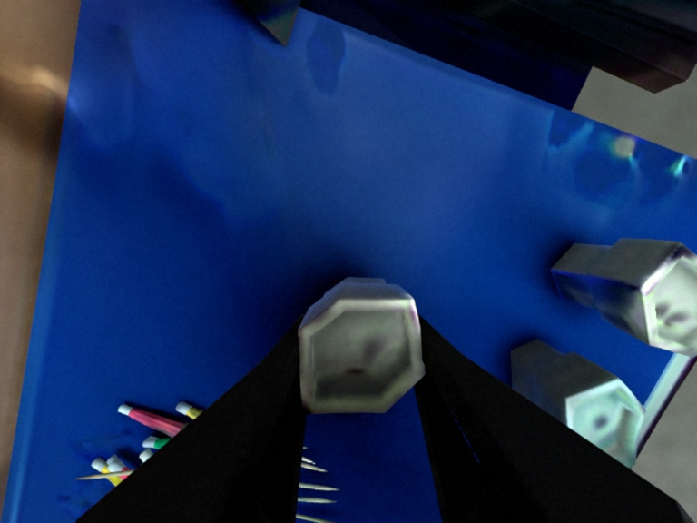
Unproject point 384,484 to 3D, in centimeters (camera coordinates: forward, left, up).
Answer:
(18.8, -2.5, -15.7)

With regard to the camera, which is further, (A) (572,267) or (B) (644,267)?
(A) (572,267)

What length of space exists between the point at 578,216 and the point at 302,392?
0.593ft

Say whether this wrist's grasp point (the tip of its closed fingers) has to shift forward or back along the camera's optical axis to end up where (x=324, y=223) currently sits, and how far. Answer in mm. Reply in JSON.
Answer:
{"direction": "forward", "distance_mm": 49}

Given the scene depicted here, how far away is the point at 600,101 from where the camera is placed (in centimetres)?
83.5

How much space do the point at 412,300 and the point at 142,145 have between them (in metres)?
0.17

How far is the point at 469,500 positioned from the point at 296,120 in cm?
17.6

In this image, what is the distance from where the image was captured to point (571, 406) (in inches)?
4.77

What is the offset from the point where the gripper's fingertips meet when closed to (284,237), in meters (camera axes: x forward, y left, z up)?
(0.050, 0.042, 0.040)

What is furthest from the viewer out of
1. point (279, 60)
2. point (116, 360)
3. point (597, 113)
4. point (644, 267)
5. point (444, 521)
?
point (597, 113)

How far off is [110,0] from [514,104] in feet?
0.73

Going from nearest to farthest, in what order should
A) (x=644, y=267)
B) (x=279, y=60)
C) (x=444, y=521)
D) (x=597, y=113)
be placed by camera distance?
(x=444, y=521) < (x=644, y=267) < (x=279, y=60) < (x=597, y=113)

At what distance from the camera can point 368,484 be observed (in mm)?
188

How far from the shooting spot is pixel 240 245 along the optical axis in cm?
16.1

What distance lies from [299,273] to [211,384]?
96 millimetres

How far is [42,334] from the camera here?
170mm

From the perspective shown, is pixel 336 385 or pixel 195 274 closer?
pixel 336 385

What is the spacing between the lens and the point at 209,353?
17.2cm

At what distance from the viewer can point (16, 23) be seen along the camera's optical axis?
12.1cm

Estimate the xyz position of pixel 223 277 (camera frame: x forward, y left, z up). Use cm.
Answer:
(16.4, 7.7, -1.0)

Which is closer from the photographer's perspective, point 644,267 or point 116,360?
point 644,267

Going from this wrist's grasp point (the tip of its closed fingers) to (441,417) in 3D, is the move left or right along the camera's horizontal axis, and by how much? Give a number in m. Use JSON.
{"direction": "right", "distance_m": 0.026}

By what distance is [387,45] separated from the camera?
5.65 inches

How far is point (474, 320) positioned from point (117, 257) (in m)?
0.22

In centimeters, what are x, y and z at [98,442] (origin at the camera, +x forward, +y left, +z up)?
(18.3, 17.1, -12.4)

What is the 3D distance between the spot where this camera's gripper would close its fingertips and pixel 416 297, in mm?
68

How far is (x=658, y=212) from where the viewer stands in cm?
15.7
